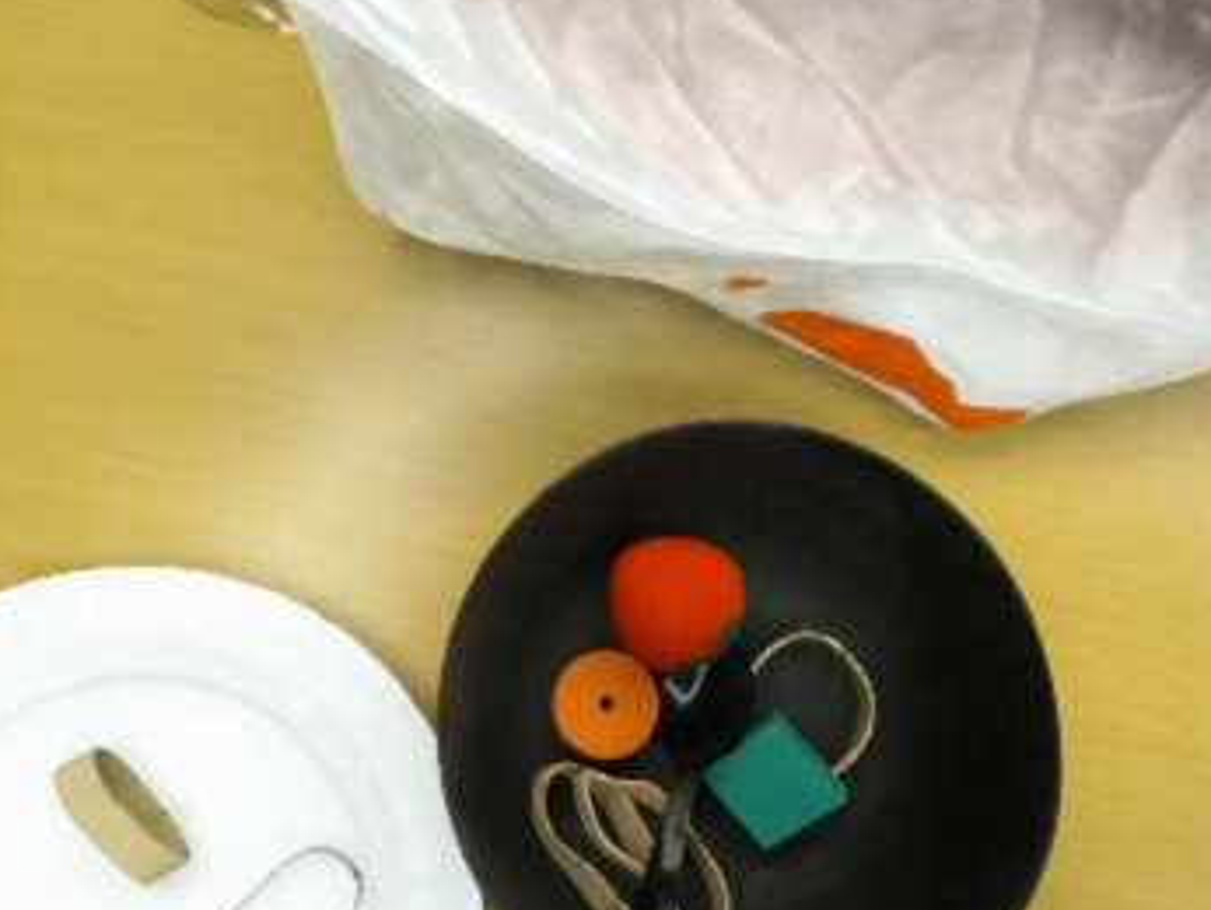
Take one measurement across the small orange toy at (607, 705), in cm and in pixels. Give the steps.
Real span ~ 3.6 cm
Endpoints: (549, 705), (658, 705)
Span in pixels = 658 - 549 = 109 px
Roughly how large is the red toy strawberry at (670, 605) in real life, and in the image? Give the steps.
Real span ~ 4.2 cm
Endpoints: (609, 605), (749, 605)
Span in pixels = 749 - 609 = 140 px
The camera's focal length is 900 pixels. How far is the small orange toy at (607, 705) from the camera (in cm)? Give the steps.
Depth = focal length * real span / span in pixels = 900 * 3.6 / 109 = 29.7 cm
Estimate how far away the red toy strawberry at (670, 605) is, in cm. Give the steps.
Depth = focal length * real span / span in pixels = 900 * 4.2 / 140 = 27.0 cm
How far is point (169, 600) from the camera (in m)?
0.294
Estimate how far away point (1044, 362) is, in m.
0.308
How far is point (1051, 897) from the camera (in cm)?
30.0
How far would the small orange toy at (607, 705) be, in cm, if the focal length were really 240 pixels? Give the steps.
Depth = focal length * real span / span in pixels = 240 * 3.6 / 109 = 7.9 cm
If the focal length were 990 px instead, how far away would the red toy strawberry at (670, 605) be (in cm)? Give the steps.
Depth = focal length * real span / span in pixels = 990 * 4.2 / 140 = 29.7 cm
